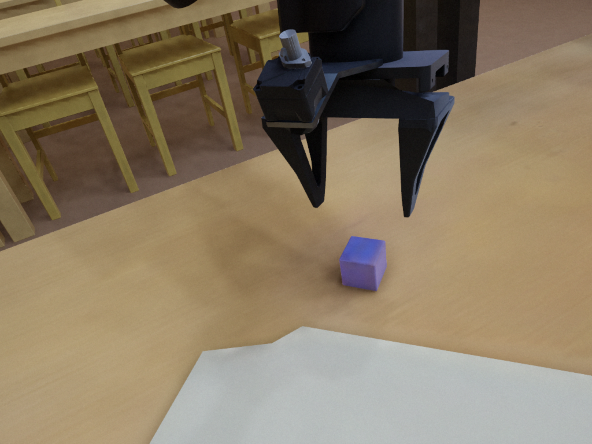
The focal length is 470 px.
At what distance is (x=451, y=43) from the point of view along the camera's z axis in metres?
0.853

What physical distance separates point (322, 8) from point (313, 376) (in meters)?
0.219

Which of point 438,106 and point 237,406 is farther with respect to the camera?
point 237,406

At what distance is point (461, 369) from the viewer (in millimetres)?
290

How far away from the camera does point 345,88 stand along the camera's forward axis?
270 millimetres

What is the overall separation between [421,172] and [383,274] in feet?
0.311

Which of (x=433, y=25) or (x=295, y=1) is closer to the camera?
(x=295, y=1)

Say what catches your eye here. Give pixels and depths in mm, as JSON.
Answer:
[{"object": "purple cube", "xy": [356, 256], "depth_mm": 354}]

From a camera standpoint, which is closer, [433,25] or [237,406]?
[237,406]

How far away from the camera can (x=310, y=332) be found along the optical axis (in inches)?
12.97

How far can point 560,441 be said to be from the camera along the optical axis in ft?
0.806

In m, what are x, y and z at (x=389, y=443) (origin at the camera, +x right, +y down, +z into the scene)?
(0.052, 0.121, 0.259)

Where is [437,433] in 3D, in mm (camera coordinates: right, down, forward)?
(78, 116, 259)

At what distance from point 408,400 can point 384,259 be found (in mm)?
119

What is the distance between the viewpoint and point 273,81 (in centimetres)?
20.8

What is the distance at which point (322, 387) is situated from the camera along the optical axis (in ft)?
0.965

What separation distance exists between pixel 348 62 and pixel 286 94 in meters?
0.075

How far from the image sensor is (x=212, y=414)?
290mm
